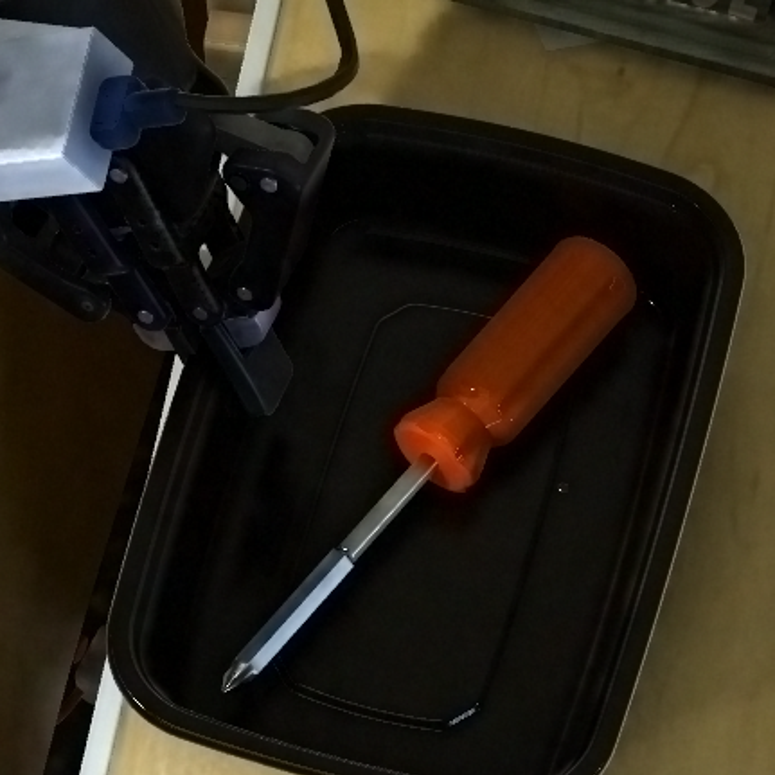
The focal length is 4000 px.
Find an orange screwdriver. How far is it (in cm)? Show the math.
Pixel: (473, 398)
Endpoints: (223, 690), (614, 254)
Apparent size = sqrt((614 - 223)**2 + (690 - 254)**2) = 586 px
Physical size ~ 18.1 cm
Distance = focal length * physical size / apparent size = 4000 * 18.1 / 586 = 123.5 cm
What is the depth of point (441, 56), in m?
1.296
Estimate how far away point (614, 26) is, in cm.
128.8
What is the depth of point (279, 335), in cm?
122.3
